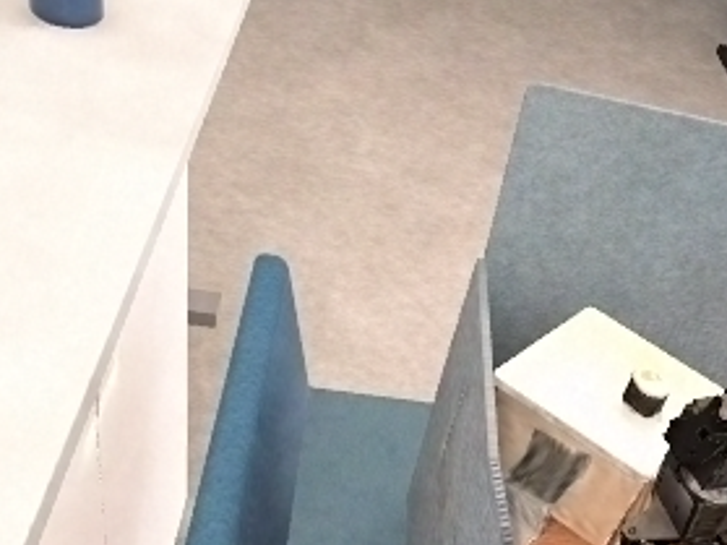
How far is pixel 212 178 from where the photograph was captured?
2.374 metres

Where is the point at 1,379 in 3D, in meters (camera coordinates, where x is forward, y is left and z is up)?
(0.726, 0.253, -0.080)

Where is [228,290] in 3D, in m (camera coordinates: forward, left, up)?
(2.031, 0.269, -0.045)

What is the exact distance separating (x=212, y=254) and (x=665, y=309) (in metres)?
1.413

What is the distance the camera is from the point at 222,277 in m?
2.065

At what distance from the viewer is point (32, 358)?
747 millimetres

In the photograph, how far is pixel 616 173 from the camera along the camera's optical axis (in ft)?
2.529

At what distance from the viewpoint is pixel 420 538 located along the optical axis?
854 millimetres

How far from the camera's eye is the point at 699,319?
33.41 inches

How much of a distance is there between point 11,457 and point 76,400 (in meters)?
0.066

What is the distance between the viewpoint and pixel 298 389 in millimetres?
1046

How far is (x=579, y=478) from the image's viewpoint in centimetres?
71.2

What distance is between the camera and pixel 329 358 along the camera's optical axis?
189.7 centimetres

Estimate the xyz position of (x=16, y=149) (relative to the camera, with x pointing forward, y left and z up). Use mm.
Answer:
(976, 314, 107)
